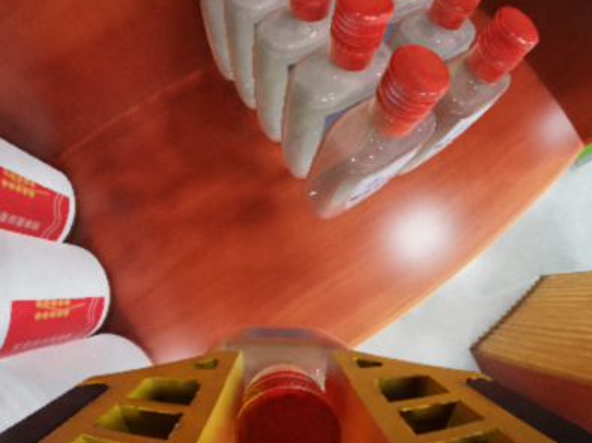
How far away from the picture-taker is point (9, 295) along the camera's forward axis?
121mm

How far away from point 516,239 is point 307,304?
4.818ft

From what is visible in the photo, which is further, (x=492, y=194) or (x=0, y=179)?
(x=492, y=194)

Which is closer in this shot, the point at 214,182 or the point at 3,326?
the point at 3,326

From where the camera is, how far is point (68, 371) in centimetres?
13.7

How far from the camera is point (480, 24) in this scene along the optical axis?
297mm

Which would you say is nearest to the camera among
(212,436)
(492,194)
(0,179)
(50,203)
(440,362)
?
(212,436)

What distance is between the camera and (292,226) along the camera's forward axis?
0.25 m

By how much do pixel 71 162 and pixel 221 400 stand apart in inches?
11.09

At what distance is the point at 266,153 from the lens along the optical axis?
0.26 metres

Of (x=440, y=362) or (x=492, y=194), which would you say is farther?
(x=440, y=362)

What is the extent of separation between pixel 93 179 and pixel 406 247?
259 mm

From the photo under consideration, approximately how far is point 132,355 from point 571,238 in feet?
6.21

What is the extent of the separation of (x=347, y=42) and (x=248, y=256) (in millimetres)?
167

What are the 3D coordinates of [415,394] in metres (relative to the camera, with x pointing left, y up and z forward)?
(-0.024, -0.034, 0.060)

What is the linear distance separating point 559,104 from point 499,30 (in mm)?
271

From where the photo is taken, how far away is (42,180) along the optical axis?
19.7 cm

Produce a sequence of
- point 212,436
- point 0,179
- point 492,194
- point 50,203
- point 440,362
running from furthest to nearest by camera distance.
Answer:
point 440,362 → point 492,194 → point 50,203 → point 0,179 → point 212,436

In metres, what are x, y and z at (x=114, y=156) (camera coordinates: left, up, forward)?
(0.151, 0.053, 0.253)

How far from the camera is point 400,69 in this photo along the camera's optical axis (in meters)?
0.10

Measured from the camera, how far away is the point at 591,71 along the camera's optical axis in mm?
224

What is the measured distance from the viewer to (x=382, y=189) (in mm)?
259

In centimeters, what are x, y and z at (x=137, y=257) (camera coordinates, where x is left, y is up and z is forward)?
(12.1, -2.9, 24.1)
